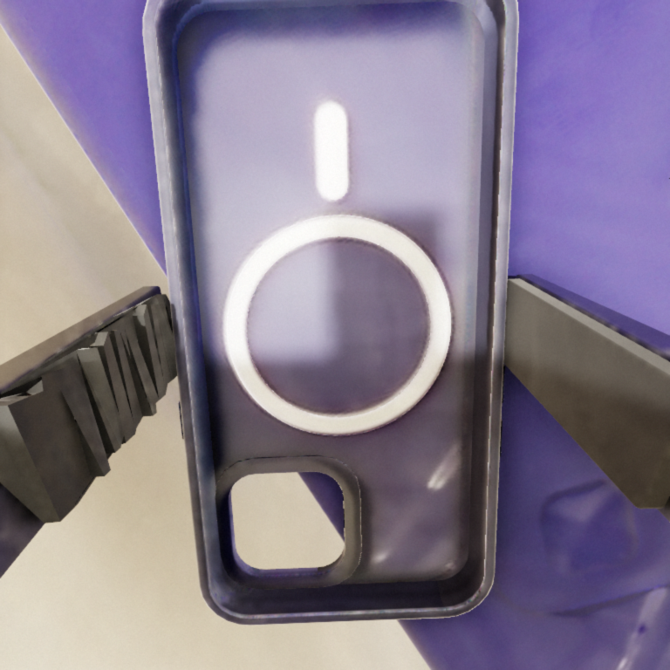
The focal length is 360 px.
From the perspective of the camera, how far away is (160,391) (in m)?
0.08

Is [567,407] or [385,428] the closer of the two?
[567,407]

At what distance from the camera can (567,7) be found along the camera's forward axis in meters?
0.08

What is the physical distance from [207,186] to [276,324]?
0.04 meters

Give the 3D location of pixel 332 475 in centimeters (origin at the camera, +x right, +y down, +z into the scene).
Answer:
(-0.1, 3.8, 9.6)

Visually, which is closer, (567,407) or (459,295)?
(567,407)

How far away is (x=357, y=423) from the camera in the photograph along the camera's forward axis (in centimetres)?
9.4

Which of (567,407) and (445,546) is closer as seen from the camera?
(567,407)

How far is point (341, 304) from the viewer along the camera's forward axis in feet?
0.29

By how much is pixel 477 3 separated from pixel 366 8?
0.02 metres

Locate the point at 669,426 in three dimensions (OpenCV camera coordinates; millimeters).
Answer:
(40, 11, 43)

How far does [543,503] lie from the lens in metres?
0.10

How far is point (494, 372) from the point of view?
84 millimetres

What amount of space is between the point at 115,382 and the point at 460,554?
0.322ft

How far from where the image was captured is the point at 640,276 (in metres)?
0.09

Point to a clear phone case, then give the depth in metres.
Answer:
(367, 368), 0.092 metres

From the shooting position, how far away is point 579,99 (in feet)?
0.28

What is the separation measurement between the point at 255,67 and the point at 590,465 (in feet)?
0.43
